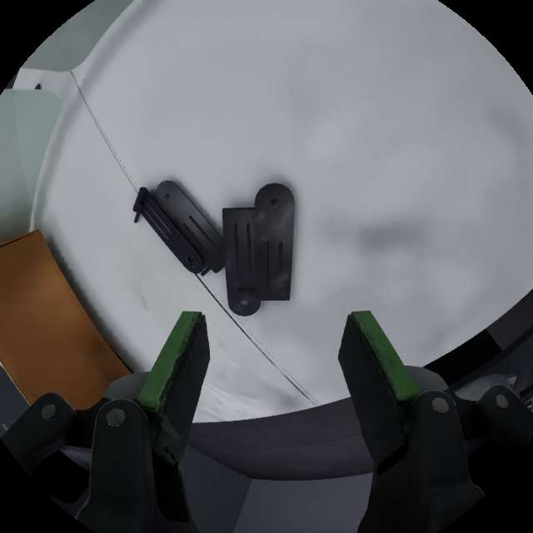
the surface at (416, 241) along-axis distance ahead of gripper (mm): 82
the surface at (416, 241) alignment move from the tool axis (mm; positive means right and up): (+119, +15)
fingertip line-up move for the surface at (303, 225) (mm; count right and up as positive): (+26, +19)
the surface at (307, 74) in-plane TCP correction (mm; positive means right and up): (+28, +143)
